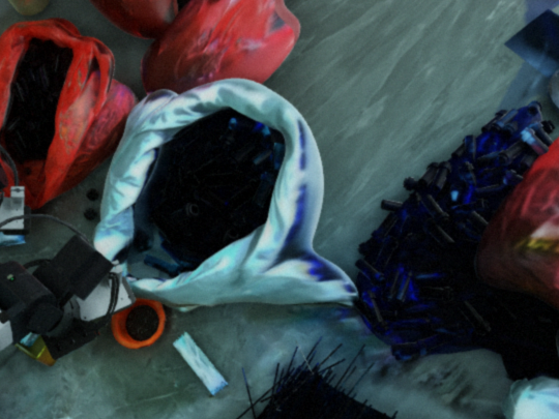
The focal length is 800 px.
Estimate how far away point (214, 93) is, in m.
1.164
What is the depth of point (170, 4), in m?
1.406
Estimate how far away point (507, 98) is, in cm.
128.5
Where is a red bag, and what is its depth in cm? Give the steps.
Location: (229, 12)
Edges: (144, 88), (284, 4)
Size in pixels = sqrt((284 - 144)^2 + (88 - 4)^2) = 163 px
Actual size ≈ 27.7 cm
Distance from the camera = focal length * actual size / size in pixels = 800 * 27.7 / 163 = 136.0 cm
